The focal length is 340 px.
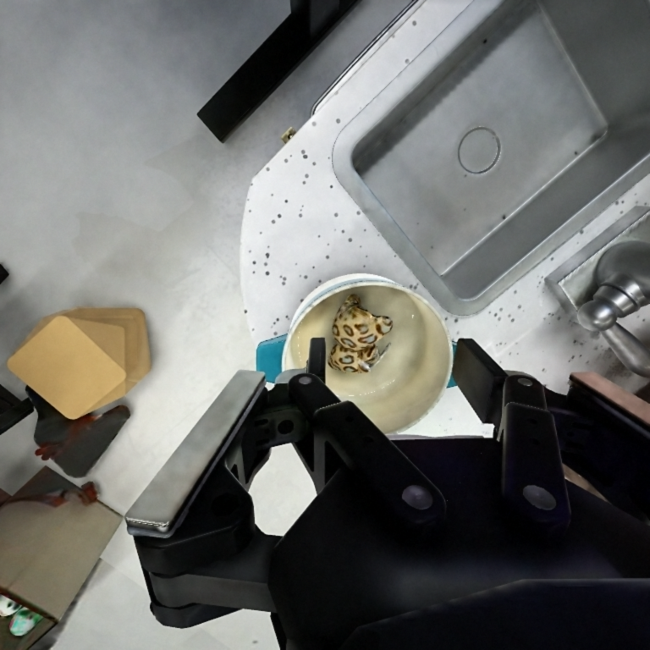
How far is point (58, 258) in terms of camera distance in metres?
0.808

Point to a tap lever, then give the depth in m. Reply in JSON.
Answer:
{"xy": [628, 349], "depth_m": 0.259}

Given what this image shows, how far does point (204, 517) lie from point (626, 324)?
0.388 metres

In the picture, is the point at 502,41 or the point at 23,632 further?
the point at 23,632

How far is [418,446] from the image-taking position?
0.304ft

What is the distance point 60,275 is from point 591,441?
102.2 cm

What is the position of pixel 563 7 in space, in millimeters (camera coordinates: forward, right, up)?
(281, 195, 260)

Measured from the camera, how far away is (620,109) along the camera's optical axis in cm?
30.4

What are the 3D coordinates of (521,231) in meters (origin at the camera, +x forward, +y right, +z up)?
(0.314, 0.180, 0.086)

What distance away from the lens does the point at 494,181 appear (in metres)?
0.334

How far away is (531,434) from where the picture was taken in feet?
0.287

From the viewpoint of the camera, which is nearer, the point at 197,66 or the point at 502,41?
the point at 502,41

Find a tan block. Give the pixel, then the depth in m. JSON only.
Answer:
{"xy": [101, 344], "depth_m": 0.702}

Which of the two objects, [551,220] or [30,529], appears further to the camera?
[30,529]

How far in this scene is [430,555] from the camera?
2.55 inches

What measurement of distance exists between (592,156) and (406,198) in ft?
0.568

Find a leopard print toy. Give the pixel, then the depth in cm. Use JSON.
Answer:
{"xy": [356, 321], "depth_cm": 25.5}

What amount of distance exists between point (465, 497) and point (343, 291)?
22.0 cm

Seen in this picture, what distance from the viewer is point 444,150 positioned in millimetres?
324

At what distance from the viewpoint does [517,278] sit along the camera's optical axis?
11.49 inches
